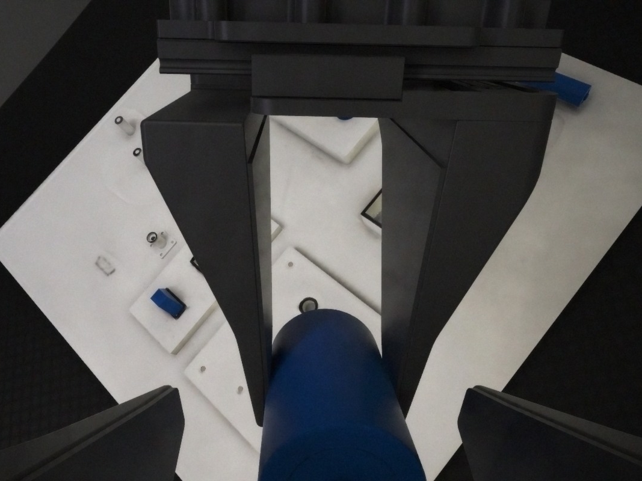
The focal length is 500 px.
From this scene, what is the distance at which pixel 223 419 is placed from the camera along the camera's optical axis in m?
0.318

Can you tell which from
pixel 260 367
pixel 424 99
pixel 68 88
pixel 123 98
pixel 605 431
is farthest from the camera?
pixel 68 88

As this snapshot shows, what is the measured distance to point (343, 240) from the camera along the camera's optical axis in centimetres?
34.2

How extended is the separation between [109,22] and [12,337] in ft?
1.029

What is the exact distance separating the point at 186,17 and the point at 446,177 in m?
0.063

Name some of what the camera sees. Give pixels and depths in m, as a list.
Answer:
- small blue block [163, 300]: 0.328 m

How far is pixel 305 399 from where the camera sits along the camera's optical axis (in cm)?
10.2

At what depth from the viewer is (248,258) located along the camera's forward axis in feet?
0.353

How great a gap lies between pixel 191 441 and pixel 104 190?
216 millimetres

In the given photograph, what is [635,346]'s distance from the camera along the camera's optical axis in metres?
0.289

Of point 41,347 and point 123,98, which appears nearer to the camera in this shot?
point 41,347

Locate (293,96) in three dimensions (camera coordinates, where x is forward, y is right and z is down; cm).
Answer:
(9.6, -0.5, -2.8)

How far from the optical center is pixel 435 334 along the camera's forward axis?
118mm

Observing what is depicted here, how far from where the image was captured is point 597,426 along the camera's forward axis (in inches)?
2.51

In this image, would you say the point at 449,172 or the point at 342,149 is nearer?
the point at 449,172

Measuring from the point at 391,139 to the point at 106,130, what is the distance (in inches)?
13.87

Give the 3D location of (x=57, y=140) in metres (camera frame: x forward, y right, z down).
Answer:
(0.445, -0.243, -0.092)

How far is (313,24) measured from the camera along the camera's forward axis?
0.295 feet
